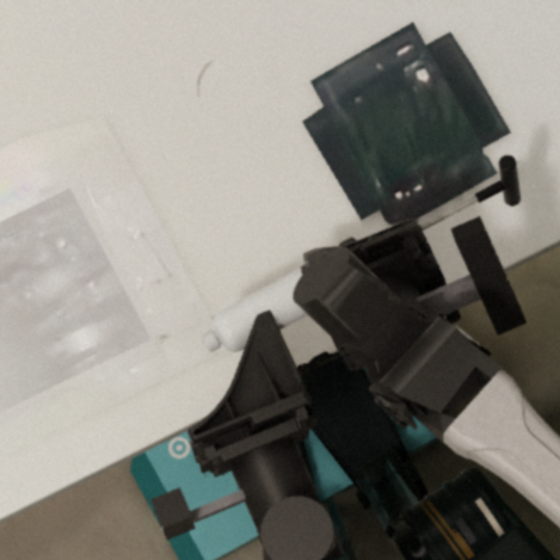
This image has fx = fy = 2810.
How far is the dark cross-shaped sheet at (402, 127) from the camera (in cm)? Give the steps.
Physical size: about 15.2 cm
Endpoints: (330, 169), (482, 81)
Size in pixels = sqrt((482 - 330)^2 + (169 - 81)^2) = 176 px
Depth = focal length * physical size / size in pixels = 2810 * 15.2 / 176 = 242.7 cm
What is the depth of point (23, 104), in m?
2.40
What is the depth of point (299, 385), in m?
2.24
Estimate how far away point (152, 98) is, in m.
2.41
